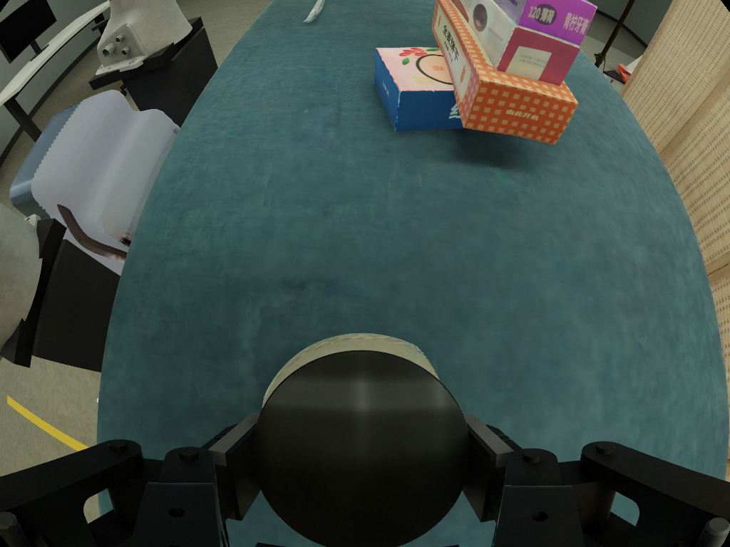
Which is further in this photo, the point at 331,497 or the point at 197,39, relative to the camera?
the point at 197,39

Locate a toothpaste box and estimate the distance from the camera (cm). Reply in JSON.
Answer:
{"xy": [512, 49], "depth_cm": 16.3}

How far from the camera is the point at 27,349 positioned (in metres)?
0.181

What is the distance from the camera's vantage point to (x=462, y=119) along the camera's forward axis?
0.737 ft

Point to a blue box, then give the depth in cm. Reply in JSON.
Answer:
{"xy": [412, 89], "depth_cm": 23.8}

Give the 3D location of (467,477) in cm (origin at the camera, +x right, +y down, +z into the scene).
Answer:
(3.1, 6.1, 7.5)

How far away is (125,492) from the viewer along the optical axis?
43mm

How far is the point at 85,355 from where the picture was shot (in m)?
0.270

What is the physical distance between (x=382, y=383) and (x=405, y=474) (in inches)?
1.12

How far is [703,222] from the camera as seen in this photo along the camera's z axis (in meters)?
0.496

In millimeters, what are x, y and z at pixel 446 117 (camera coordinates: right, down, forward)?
(81, -155, 274)

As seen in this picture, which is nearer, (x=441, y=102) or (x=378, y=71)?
(x=441, y=102)

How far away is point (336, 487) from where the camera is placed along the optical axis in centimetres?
7.3

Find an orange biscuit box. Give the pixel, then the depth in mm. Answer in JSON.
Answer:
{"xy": [529, 99], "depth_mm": 186}

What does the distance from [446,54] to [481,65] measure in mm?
102

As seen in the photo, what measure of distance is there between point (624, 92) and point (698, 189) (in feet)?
2.293

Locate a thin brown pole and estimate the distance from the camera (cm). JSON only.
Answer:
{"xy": [611, 39], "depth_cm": 62.2}

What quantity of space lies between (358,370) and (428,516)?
5.0 centimetres

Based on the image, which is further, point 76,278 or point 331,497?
point 76,278

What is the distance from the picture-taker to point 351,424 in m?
0.081

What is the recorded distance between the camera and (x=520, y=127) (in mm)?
214
